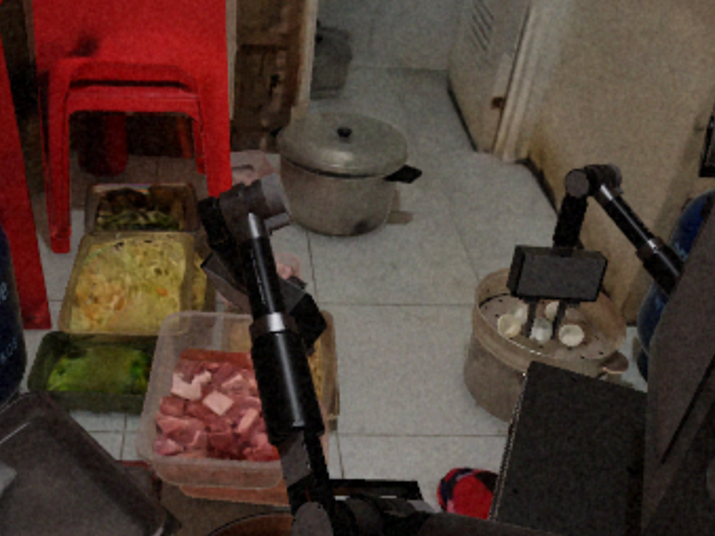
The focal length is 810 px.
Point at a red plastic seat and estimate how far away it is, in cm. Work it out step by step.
Position in the image: (104, 13)
Endpoints: (38, 98), (227, 85)
Size in pixels = √((227 - 38)² + (98 - 85)²) = 189 px
Real size ≈ 40.2 cm
Depth = focal length · real size / size in pixels = 810 · 40.2 / 189 = 172.3 cm
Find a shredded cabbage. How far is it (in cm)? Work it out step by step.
Position in the image: (129, 294)
Endpoints: (76, 284), (181, 284)
Size in pixels = 181 - 76 = 105 px
Real size ≈ 21.7 cm
Depth = focal length · real size / size in pixels = 810 · 21.7 / 105 = 167.4 cm
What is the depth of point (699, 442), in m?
0.67
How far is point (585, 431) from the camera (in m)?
1.06
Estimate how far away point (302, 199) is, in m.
2.04
